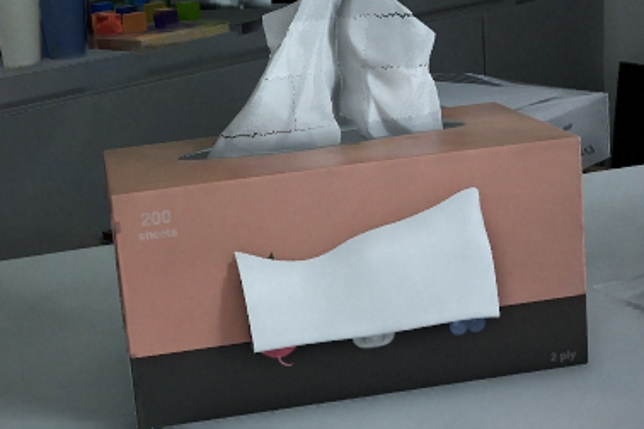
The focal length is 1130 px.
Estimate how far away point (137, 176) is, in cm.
57.4
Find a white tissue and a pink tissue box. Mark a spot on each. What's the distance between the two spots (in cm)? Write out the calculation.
White tissue: at (322, 33), depth ≈ 60.6 cm
Pink tissue box: at (537, 169), depth ≈ 56.5 cm
Offset in the image plane ≈ 12.6 cm
Depth offset = 60.6 − 56.5 = 4.1 cm
Straight-line distance = √(offset in the image plane² + depth offset²) = √(12.6² + 4.1²) = 13.3 cm
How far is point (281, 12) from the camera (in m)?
0.667
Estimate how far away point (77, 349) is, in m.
0.684
